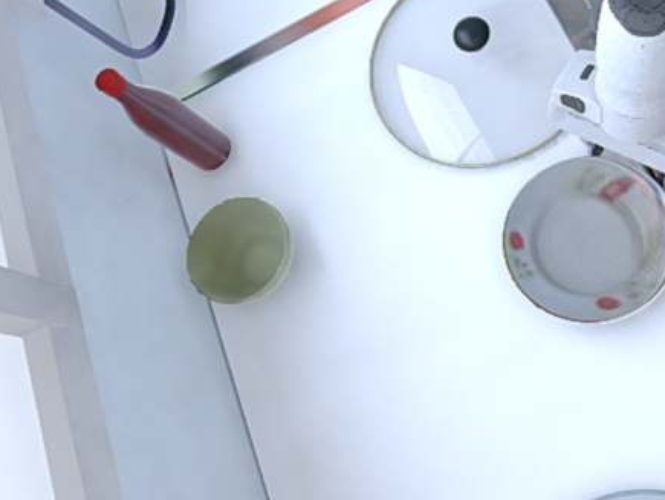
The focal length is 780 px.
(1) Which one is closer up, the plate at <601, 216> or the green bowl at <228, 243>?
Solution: Should be the plate.
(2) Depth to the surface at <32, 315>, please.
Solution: It's about 68.8 cm away.
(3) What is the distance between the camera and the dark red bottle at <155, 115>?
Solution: About 100.1 cm.
